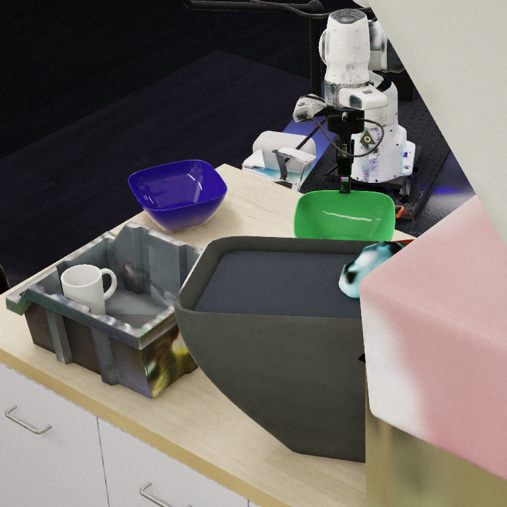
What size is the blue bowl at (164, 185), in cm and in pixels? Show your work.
Real size ≈ 20.1 cm
Edge pixels: (140, 205), (225, 183)
Apparent size = √((225 - 140)² + (205 - 183)²) = 88 px
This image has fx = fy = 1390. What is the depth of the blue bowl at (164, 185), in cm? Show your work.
Depth = focal length · real size / apparent size = 1390 · 20.1 / 88 = 317.5 cm
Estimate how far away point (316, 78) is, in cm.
369.3
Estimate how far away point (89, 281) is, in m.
2.742
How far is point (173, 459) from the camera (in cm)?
248.3
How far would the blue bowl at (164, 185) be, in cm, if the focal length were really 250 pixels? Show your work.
Depth = focal length · real size / apparent size = 250 · 20.1 / 88 = 57.1 cm
